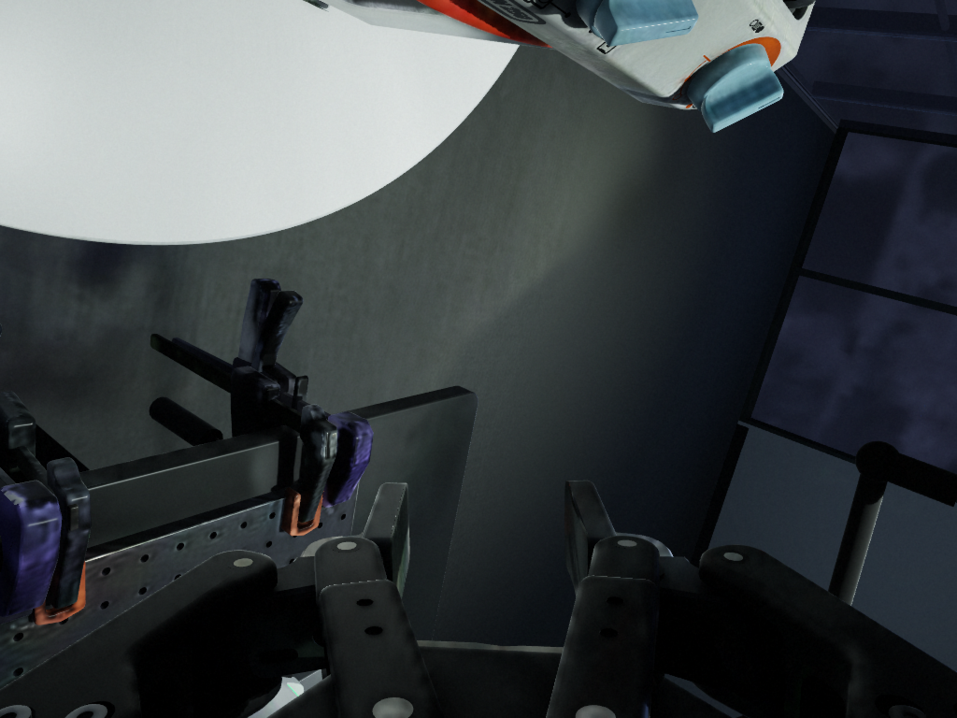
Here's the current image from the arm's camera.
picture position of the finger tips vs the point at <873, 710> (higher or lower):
higher
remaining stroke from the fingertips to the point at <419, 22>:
35.9 centimetres
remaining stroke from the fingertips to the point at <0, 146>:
28.0 centimetres
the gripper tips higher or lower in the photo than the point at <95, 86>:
lower
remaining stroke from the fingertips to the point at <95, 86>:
31.8 centimetres
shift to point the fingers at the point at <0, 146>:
28.6 centimetres to the left / 12.1 centimetres up
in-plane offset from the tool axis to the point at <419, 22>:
4.1 centimetres to the left / 21.1 centimetres up
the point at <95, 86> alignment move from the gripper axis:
24.5 centimetres to the left / 16.2 centimetres up
